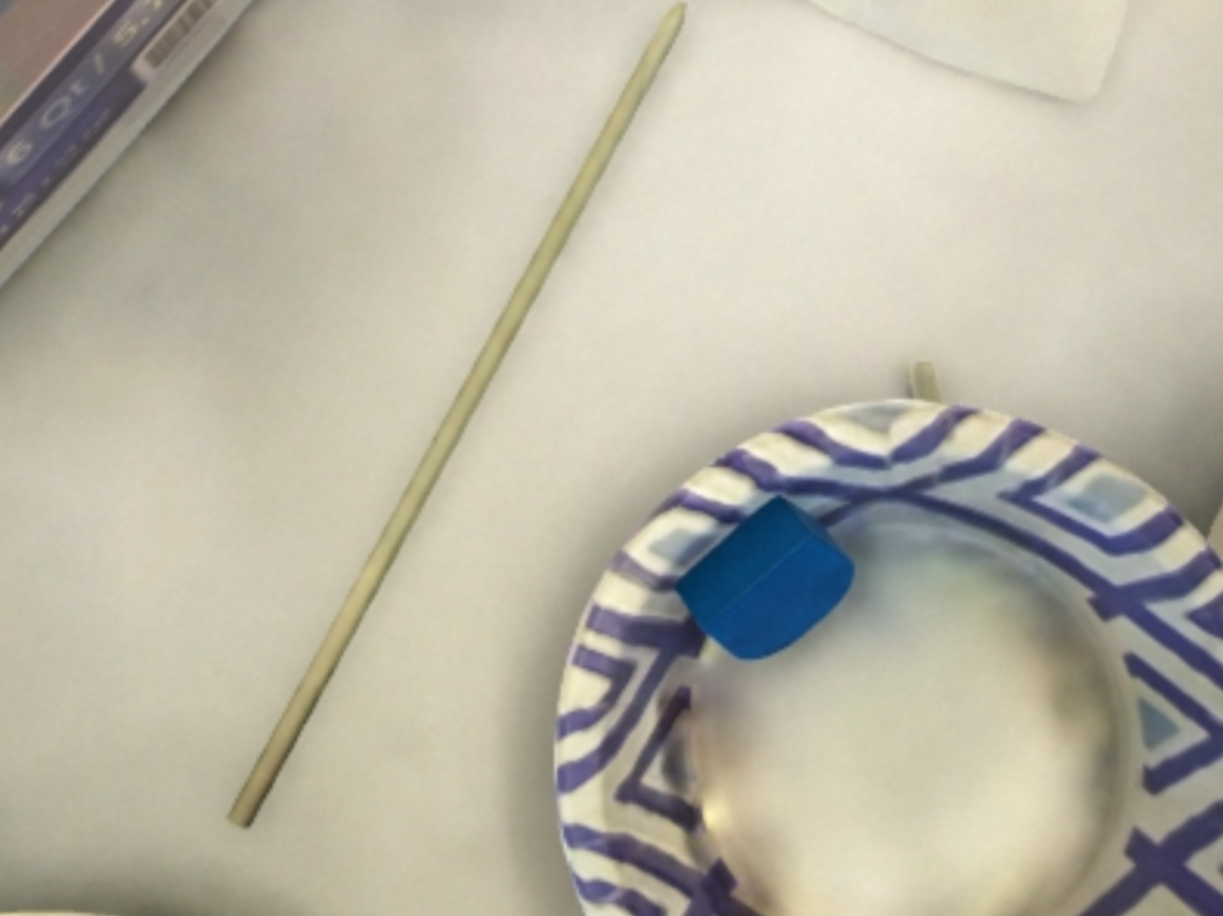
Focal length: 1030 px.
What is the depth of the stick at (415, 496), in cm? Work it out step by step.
Actual size ~ 21.7 cm
Endpoints: (236, 825), (685, 3)
Apparent size = sqrt((685 - 236)**2 + (825 - 3)**2) = 937 px
Depth = focal length * actual size / apparent size = 1030 * 21.7 / 937 = 23.9 cm
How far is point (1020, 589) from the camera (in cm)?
24.2
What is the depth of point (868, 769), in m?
0.245
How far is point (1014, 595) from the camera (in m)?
0.243
